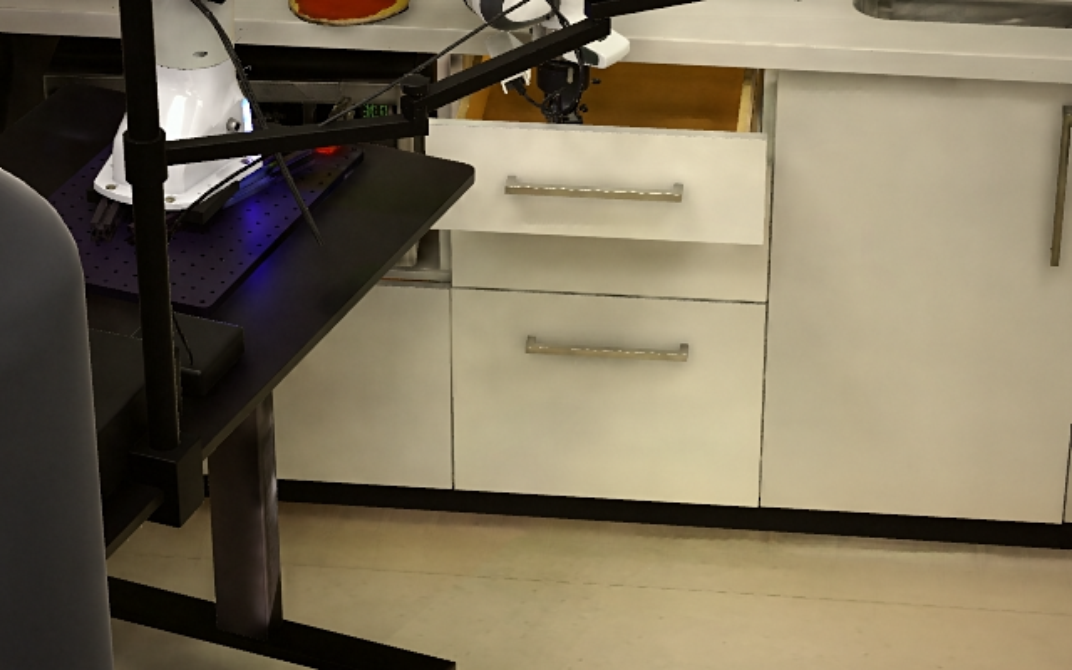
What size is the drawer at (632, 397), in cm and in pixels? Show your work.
True size: about 45.6 cm
Edges: (452, 389), (761, 404)
Apparent size = sqrt((761 - 452)^2 + (404 - 389)^2) = 309 px
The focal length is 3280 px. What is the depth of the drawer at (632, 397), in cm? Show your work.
Distance from the camera = focal length * true size / apparent size = 3280 * 45.6 / 309 = 484.0 cm
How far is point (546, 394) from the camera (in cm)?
481.7
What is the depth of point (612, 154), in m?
4.341
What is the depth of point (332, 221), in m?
4.031
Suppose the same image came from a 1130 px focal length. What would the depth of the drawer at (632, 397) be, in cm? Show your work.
Distance from the camera = focal length * true size / apparent size = 1130 * 45.6 / 309 = 166.8 cm
